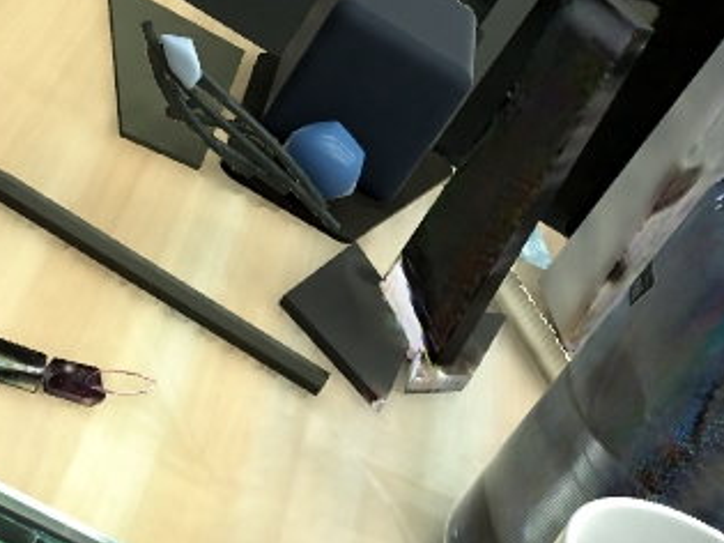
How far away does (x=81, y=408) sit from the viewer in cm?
62.8

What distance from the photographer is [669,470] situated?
602 millimetres

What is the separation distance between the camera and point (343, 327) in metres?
0.761

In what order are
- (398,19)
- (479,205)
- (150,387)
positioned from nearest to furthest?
(150,387) < (479,205) < (398,19)

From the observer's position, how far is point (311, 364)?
0.715 m

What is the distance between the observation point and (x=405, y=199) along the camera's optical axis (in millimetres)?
904

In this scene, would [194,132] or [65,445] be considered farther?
[194,132]

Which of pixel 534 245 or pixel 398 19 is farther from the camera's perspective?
pixel 534 245

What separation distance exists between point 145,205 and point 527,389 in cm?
19.5

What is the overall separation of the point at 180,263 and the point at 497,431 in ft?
0.511

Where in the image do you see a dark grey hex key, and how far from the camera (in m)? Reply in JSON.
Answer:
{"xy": [281, 355], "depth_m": 0.711}

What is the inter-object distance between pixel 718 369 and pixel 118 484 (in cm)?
20.2

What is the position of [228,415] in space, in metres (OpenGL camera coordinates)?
(-0.050, -0.053, -0.675)

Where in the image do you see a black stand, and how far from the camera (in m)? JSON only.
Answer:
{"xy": [417, 320], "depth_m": 0.781}

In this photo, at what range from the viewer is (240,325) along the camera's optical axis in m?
0.709

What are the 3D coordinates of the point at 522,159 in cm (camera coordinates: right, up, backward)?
(6.5, 4.5, -73.8)

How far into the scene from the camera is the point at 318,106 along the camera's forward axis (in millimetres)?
853

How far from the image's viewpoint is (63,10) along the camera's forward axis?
34.07 inches

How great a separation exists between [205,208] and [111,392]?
6.61 inches
